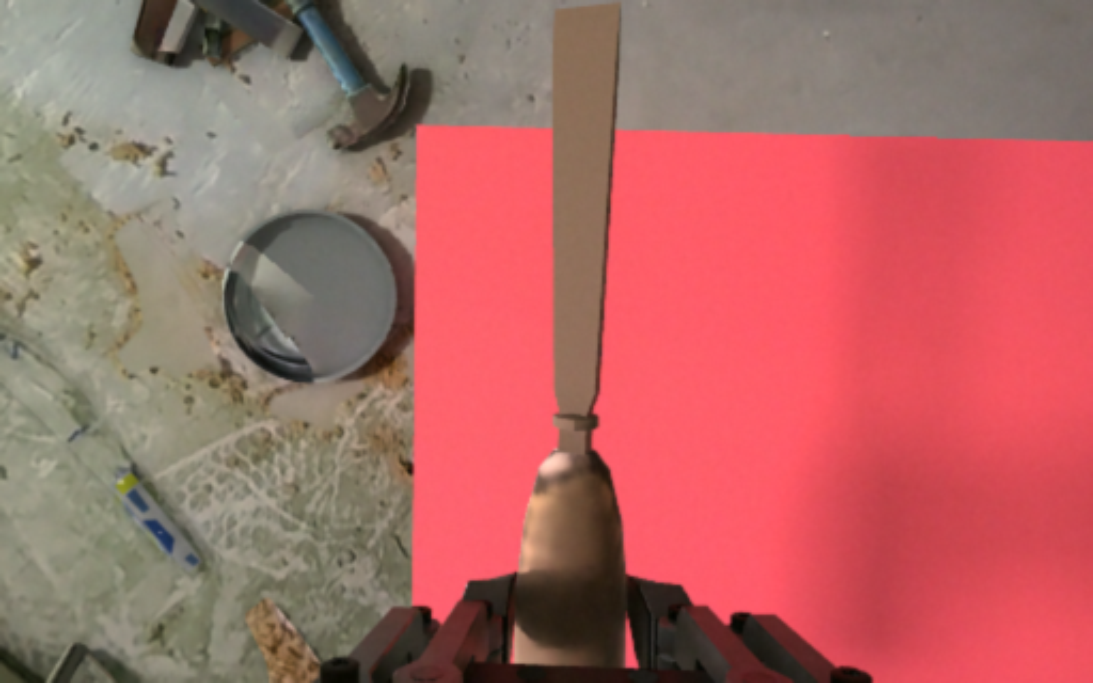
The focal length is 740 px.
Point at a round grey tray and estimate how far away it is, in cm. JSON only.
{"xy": [327, 272], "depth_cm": 76.8}
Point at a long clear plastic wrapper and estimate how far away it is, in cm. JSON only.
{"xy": [80, 425], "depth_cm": 77.8}
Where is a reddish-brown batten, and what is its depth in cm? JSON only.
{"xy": [150, 28], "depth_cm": 73.9}
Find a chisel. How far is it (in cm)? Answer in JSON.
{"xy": [581, 609], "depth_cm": 19.8}
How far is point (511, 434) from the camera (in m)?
0.312
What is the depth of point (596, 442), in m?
0.312
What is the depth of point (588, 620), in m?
0.199
